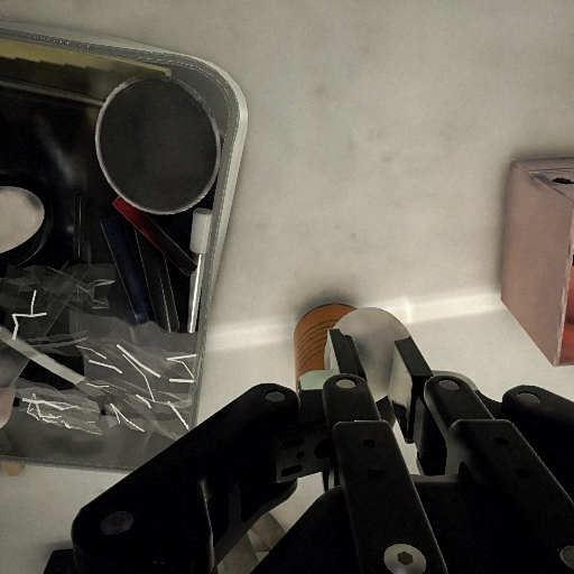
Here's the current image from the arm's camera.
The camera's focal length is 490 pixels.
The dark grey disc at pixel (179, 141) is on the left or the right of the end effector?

left

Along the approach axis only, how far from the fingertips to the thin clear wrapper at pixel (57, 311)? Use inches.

2.8 inches

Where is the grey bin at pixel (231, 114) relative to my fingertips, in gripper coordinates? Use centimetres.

left: 4.9 centimetres / up: 8.0 centimetres / forward: 4.6 centimetres

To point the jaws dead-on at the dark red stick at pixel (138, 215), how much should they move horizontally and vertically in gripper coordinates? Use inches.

left: 3.7 inches / up: 1.5 inches

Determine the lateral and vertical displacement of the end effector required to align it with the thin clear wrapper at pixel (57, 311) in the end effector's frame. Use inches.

left: 5.5 inches / down: 0.4 inches

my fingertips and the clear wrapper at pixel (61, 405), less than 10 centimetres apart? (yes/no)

no

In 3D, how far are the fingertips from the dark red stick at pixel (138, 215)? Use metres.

0.123 metres

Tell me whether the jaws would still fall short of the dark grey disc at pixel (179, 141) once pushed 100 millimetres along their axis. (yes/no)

no

